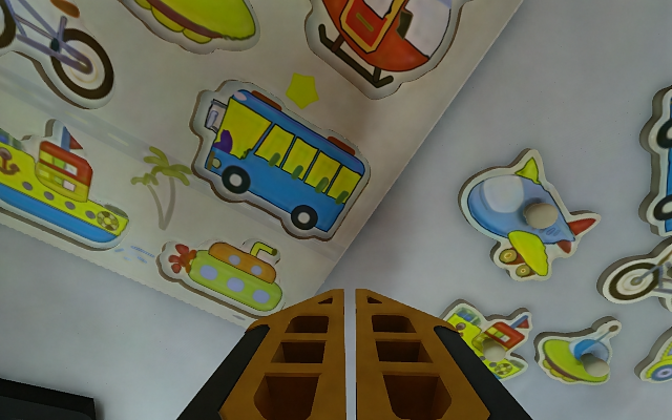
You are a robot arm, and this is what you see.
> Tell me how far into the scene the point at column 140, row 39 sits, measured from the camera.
approximately 9.4 cm
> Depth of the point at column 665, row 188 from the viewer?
approximately 11.3 cm
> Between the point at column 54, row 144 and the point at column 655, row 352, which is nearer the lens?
the point at column 54, row 144
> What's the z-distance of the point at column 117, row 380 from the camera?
approximately 18.5 cm
